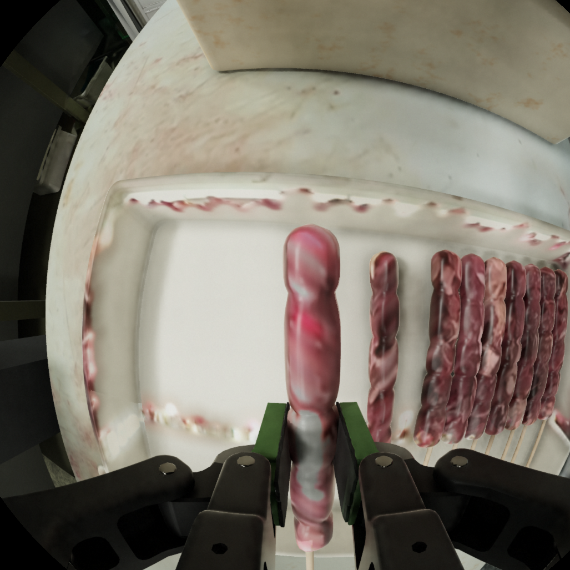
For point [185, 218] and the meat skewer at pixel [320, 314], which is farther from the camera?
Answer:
point [185, 218]
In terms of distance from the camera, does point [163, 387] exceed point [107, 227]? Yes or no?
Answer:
yes
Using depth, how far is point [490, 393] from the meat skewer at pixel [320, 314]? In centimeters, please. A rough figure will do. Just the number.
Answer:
17
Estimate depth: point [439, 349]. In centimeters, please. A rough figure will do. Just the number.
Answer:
15
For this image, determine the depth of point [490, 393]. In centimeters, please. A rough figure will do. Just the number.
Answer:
14
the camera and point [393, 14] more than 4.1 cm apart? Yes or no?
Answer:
yes
